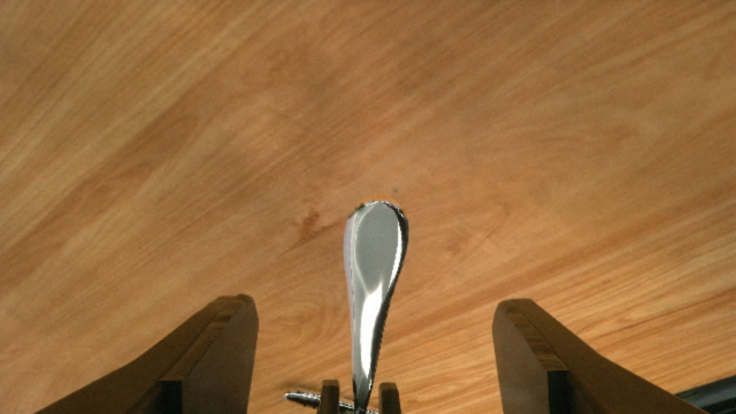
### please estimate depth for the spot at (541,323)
12.8 centimetres.

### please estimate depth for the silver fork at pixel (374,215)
19.8 centimetres.

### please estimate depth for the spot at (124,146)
25.5 centimetres.

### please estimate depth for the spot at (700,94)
22.9 centimetres.

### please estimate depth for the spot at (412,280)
30.9 centimetres.

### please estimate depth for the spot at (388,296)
22.0 centimetres.

